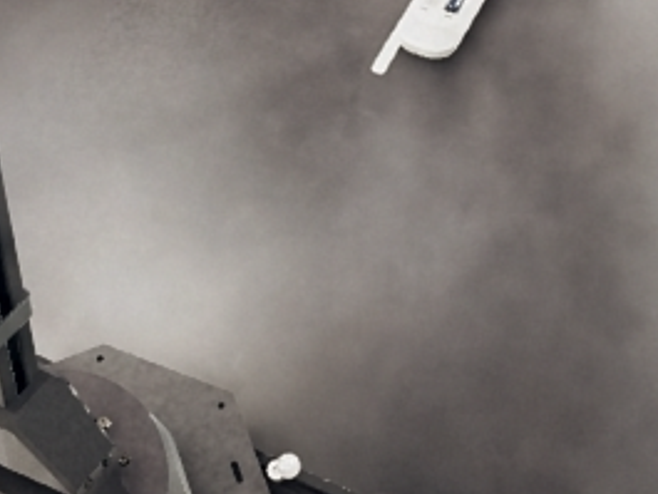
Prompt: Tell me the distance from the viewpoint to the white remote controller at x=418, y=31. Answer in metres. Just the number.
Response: 0.781

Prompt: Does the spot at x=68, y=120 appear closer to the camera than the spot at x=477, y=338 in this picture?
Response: no

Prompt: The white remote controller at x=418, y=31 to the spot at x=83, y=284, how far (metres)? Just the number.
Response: 0.309

